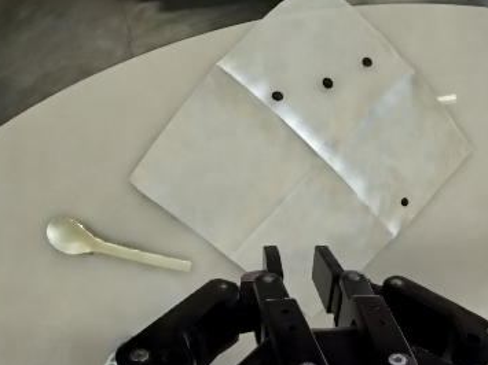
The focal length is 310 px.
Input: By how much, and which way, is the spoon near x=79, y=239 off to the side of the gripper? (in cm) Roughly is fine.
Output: Left: 19 cm.
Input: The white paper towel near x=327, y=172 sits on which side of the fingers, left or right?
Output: Right.
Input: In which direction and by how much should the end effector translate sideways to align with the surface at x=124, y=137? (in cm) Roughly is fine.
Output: Left: 13 cm.
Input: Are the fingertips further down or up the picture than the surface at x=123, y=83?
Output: Down.
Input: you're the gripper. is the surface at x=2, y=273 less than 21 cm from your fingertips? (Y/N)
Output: N.
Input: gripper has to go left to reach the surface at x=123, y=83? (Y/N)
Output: Y.
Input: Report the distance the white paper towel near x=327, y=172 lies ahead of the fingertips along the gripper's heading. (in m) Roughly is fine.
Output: Around 0.10 m.
